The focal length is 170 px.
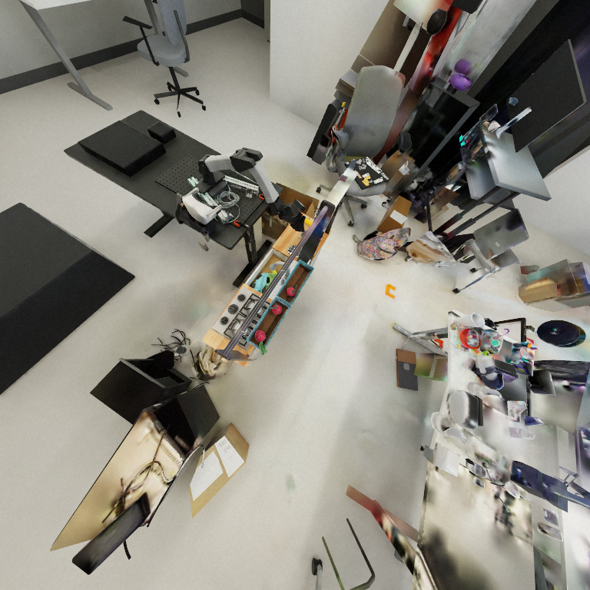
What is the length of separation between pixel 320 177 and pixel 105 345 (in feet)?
9.391

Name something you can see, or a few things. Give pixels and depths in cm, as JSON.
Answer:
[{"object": "parcel", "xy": [218, 465], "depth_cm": 102.7}, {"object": "open black box", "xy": [127, 399], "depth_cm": 94.4}, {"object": "office chair", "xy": [374, 82], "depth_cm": 136.9}, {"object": "desk", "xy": [522, 178], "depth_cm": 125.9}]

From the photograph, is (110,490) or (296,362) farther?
(296,362)

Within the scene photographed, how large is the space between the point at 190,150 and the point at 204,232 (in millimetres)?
748

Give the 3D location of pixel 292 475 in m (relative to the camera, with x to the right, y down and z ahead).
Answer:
(-0.019, 1.297, 1.245)

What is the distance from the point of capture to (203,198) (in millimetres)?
1028

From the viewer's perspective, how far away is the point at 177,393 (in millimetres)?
1206

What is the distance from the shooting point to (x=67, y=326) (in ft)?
4.191

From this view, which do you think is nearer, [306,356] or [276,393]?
[276,393]

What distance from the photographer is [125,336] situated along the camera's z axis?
137.8 centimetres

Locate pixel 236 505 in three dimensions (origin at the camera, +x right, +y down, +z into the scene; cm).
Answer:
(-39.1, 140.1, 115.0)

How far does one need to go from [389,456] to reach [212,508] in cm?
132.0

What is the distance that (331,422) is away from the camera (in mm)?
1394

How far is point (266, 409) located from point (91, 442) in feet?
3.776

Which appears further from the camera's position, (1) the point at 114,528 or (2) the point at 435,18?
(2) the point at 435,18

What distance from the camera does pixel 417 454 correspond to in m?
1.408

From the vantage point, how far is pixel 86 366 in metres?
1.279

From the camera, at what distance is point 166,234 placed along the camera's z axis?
1726 millimetres
